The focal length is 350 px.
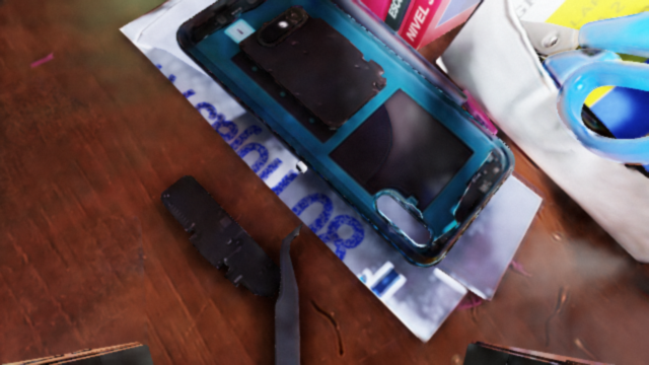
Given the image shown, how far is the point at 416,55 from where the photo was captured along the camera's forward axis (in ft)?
0.59

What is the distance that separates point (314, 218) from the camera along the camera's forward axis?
156 mm

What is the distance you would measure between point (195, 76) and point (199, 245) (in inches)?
3.32

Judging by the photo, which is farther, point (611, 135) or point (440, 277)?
point (440, 277)

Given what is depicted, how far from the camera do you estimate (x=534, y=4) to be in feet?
0.52

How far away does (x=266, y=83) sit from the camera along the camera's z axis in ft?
0.56

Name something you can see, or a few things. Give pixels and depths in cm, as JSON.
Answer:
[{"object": "dark flat plate", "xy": [311, 74], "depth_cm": 17.2}, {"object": "blue scissors", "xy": [583, 67], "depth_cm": 11.3}, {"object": "teal phone back cover", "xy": [444, 155], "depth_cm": 16.9}, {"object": "black phone component", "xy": [254, 271], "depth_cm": 14.3}, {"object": "metal tweezers", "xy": [288, 290], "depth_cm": 13.8}]

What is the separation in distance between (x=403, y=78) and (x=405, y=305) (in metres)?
0.11

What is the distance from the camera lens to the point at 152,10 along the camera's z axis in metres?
0.18

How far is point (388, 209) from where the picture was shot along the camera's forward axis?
160mm

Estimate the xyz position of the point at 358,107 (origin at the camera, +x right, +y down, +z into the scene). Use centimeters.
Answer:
(1.6, -3.6, 16.9)

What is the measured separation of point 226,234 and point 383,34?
12.8 centimetres

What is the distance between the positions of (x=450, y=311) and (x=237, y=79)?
0.475 ft

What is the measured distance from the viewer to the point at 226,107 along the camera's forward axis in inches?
6.63

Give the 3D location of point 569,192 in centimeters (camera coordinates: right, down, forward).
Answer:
(11.9, 0.5, 16.9)

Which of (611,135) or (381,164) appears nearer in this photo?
(611,135)

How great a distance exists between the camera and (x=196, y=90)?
0.17 meters

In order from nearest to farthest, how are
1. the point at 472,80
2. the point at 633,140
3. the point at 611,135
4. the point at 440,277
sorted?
the point at 633,140 < the point at 611,135 < the point at 440,277 < the point at 472,80
